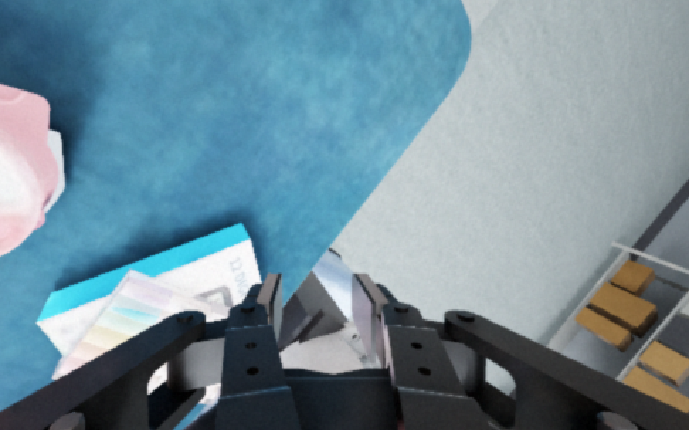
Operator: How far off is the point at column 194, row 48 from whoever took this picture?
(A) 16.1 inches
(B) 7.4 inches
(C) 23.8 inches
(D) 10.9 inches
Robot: (B) 7.4 inches
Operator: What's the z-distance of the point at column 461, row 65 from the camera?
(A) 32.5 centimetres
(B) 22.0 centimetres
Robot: (A) 32.5 centimetres
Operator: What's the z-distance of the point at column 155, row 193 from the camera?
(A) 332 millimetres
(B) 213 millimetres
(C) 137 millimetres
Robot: (B) 213 millimetres
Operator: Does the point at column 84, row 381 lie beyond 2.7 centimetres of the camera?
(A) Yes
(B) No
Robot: (A) Yes
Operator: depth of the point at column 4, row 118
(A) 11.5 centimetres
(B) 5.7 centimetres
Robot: (A) 11.5 centimetres
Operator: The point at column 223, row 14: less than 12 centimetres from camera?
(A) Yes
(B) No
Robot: (B) No
